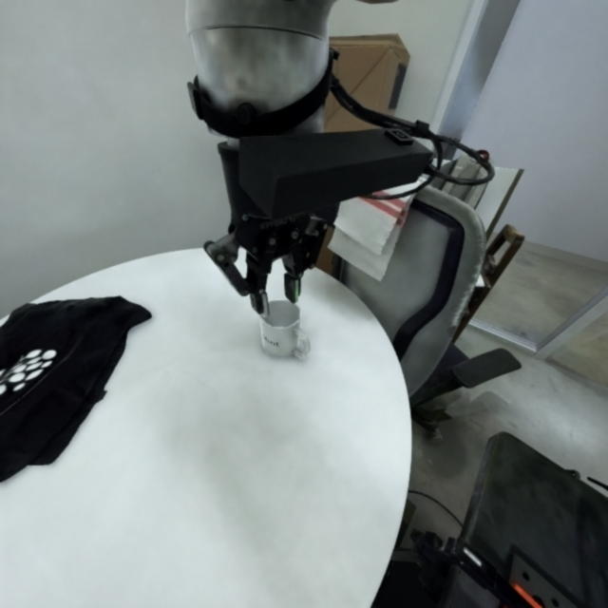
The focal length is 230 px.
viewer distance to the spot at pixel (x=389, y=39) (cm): 89.1
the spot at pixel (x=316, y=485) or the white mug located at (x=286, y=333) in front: spot at pixel (x=316, y=485)
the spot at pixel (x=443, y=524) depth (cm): 86.1
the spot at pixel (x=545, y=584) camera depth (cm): 24.6
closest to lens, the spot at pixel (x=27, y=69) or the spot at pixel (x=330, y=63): spot at pixel (x=330, y=63)
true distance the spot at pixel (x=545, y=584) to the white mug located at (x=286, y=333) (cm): 42.9
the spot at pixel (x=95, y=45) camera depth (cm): 64.2
